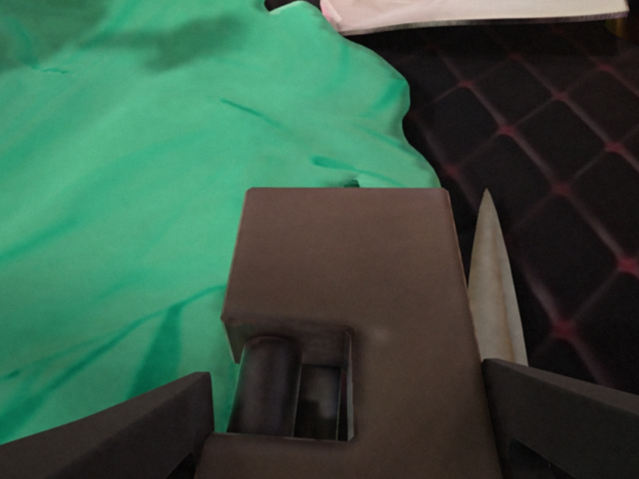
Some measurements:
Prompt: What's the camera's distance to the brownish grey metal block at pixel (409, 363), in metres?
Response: Around 0.086 m.

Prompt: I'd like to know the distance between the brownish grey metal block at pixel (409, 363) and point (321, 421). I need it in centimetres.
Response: Around 2.2 cm.

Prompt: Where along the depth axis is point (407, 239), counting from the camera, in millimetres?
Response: Around 103 mm.

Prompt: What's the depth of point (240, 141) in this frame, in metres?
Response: Around 0.231 m.

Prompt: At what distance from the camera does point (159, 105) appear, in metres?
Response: Around 0.256 m.

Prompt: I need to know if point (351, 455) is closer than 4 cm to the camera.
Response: No.

